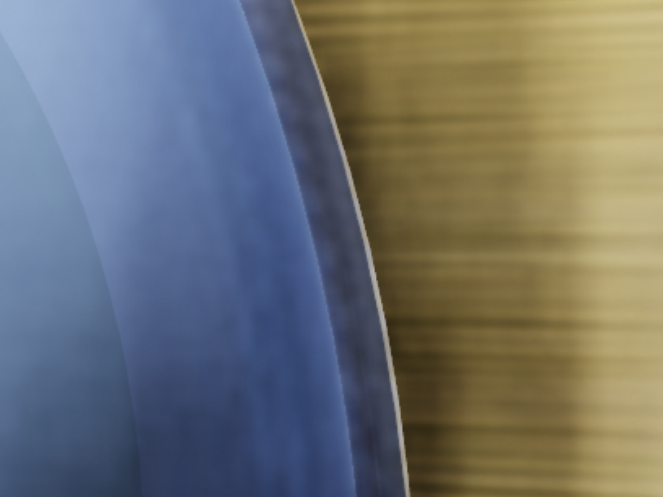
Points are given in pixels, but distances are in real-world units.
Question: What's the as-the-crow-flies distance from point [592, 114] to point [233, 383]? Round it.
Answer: 16 cm.

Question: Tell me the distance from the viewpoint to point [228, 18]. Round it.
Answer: 8 cm.

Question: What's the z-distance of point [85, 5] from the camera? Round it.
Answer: 9 cm.

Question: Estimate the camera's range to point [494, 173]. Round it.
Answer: 23 cm.

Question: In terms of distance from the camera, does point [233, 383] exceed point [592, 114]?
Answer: No.

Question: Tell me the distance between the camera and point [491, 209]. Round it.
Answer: 23 cm.

